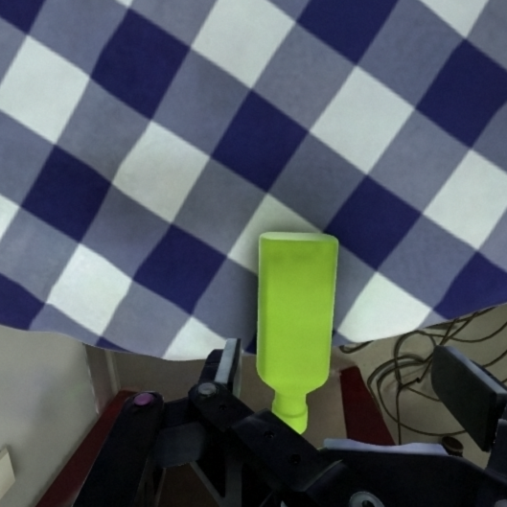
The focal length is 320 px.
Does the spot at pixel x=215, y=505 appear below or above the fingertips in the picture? Below.
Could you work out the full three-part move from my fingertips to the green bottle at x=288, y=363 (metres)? Left by 0.020 m, then down by 0.017 m, then forward by 0.012 m.
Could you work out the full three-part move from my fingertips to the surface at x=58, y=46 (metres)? Left by 0.148 m, then up by 0.154 m, then forward by 0.038 m.
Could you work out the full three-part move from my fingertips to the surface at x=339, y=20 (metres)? Right by 0.006 m, then up by 0.166 m, then forward by 0.043 m.
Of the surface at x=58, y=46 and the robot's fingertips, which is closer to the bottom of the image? The robot's fingertips.
